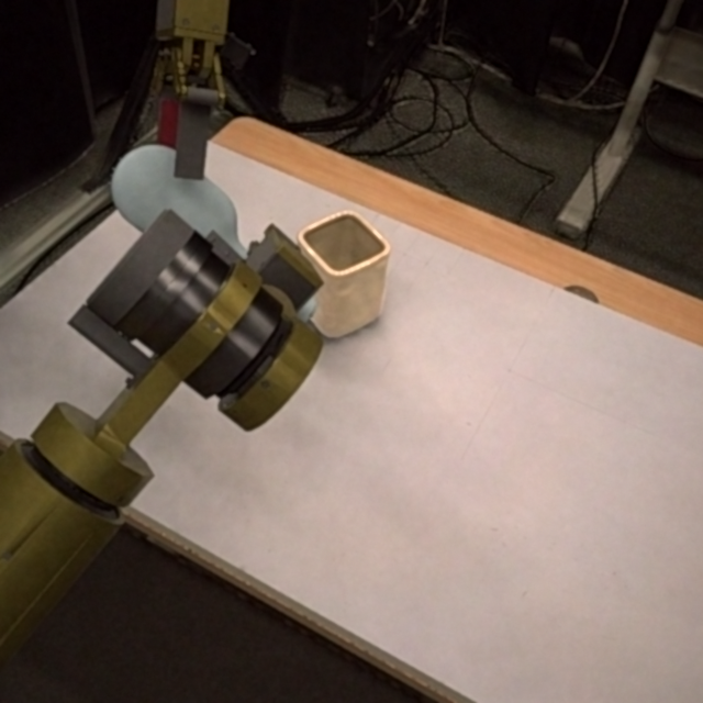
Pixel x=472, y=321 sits 97 cm from the camera.
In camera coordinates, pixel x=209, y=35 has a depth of 65 cm.
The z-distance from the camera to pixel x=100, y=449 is 39 cm.
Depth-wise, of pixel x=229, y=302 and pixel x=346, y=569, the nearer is pixel x=229, y=302.
